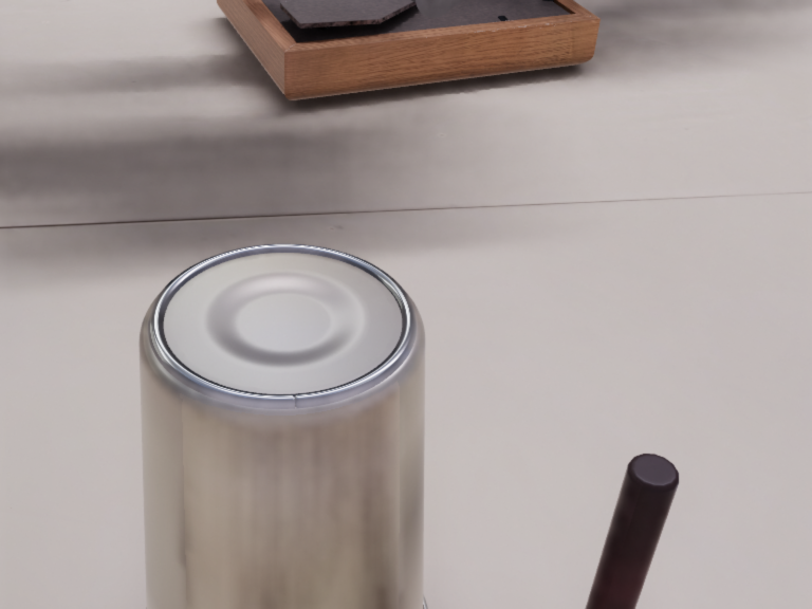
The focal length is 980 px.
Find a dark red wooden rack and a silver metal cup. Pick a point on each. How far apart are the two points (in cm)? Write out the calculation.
Dark red wooden rack: pixel (617, 558), depth ≈ 15.8 cm
Silver metal cup: pixel (243, 501), depth ≈ 15.1 cm
Gap in the image plane ≈ 6.0 cm
Depth gap = 15.8 - 15.1 = 0.7 cm
Straight-line distance = sqrt(gap in the image plane^2 + depth gap^2) = sqrt(6.0^2 + 0.7^2) = 6.0 cm
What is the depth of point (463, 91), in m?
0.490
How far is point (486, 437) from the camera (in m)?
0.296
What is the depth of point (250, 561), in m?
0.158
